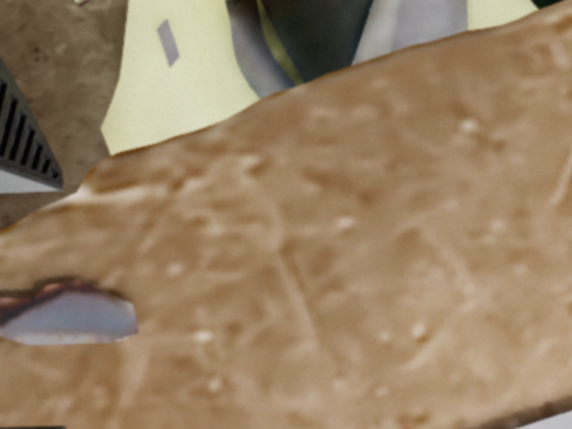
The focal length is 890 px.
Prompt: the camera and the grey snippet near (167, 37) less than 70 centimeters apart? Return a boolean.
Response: false

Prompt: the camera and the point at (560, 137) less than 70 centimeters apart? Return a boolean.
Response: true

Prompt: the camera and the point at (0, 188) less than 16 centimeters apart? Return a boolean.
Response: false

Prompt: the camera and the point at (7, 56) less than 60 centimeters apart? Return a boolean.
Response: false

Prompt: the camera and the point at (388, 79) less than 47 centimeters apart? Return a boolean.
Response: true

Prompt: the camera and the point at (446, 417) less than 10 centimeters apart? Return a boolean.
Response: false

